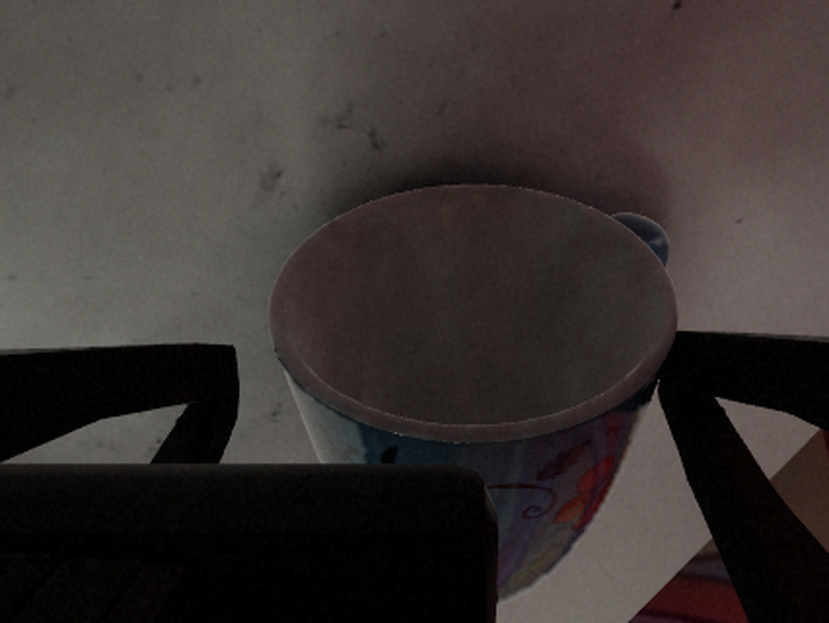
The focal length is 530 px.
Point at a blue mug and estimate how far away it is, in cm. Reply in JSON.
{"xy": [534, 328], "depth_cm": 15.6}
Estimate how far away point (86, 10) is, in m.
0.11
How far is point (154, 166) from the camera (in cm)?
12.4
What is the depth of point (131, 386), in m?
0.07
